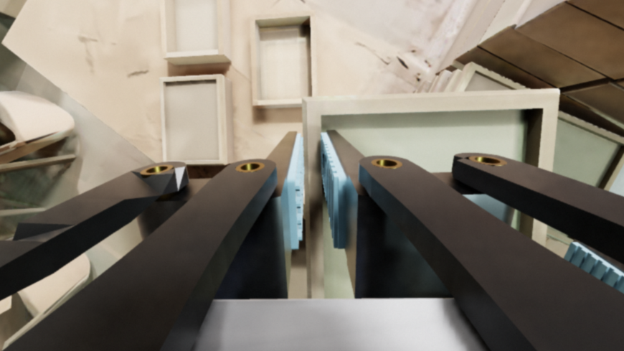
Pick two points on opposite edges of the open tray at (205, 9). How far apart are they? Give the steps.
Physical size ≈ 13.7 cm
Edge pixels: (160, 15), (230, 12)
Apparent size = √((230 - 160)² + (15 - 12)²) = 70 px
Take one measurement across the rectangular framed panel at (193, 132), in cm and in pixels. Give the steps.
Physical size ≈ 17.7 cm
Edge pixels: (191, 75), (195, 165)
Apparent size = √((195 - 191)² + (165 - 75)²) = 90 px
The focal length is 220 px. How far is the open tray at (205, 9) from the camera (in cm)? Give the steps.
Distance from the camera = focal length · physical size / apparent size = 220 · 13.7 / 70 = 43.1 cm
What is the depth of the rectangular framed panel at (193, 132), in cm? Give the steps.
Distance from the camera = focal length · physical size / apparent size = 220 · 17.7 / 90 = 43.3 cm
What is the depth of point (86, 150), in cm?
135.6
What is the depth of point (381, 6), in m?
0.445
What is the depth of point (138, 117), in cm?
49.6
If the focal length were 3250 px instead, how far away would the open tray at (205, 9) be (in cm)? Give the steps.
Distance from the camera = focal length · physical size / apparent size = 3250 · 13.7 / 70 = 636.1 cm
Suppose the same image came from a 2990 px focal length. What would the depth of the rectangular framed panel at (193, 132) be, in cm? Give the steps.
Distance from the camera = focal length · physical size / apparent size = 2990 · 17.7 / 90 = 588.0 cm
